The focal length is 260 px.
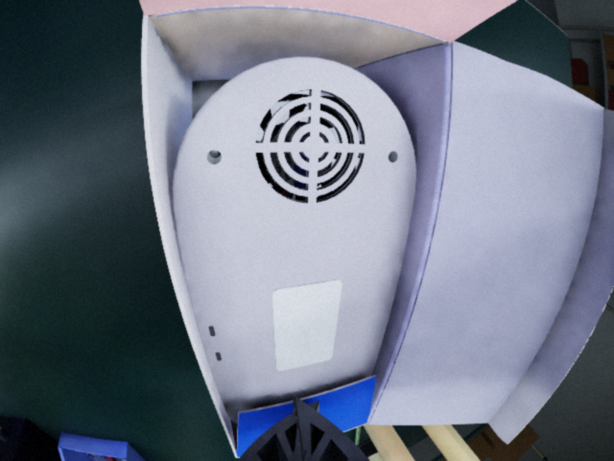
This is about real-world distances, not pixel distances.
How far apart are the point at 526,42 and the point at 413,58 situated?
0.293 m

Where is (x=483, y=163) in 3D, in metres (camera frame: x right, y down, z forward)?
(0.051, -0.019, 0.063)

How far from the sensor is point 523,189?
6.4cm

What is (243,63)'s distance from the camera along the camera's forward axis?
0.292ft

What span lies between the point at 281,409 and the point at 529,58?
39.4 centimetres

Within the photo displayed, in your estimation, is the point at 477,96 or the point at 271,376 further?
the point at 271,376

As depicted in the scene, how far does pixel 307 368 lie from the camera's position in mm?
92

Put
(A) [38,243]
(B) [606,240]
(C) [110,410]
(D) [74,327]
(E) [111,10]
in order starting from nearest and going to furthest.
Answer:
(B) [606,240] → (E) [111,10] → (A) [38,243] → (D) [74,327] → (C) [110,410]

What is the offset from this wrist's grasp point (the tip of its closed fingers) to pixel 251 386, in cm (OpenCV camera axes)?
(-2.1, -1.3, -0.2)

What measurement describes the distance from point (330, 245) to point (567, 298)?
4.28 inches

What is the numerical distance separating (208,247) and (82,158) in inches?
4.87

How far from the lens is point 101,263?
0.444ft

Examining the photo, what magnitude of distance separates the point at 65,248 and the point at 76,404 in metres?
0.207

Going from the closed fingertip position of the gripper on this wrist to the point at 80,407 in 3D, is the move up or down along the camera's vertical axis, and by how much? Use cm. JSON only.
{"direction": "down", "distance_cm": 12.4}

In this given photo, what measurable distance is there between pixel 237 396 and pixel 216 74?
14.1cm

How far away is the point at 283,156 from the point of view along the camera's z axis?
60mm

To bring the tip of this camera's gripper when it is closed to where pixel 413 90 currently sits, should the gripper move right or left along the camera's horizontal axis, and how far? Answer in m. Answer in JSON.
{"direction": "right", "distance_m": 0.034}

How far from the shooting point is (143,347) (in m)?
0.167

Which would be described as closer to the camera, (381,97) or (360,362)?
(381,97)

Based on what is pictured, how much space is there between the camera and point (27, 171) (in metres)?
0.096

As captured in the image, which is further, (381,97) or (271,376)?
(271,376)

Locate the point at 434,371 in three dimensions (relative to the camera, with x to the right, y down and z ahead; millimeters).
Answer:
(55, 61, 95)

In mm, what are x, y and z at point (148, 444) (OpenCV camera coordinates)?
(-205, 275, 217)

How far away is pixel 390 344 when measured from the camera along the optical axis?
3.78 inches

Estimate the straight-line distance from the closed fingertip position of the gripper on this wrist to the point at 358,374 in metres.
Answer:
0.029

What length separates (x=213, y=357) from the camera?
77 mm

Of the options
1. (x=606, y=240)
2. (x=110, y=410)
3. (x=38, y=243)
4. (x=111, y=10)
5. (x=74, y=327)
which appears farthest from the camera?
(x=110, y=410)
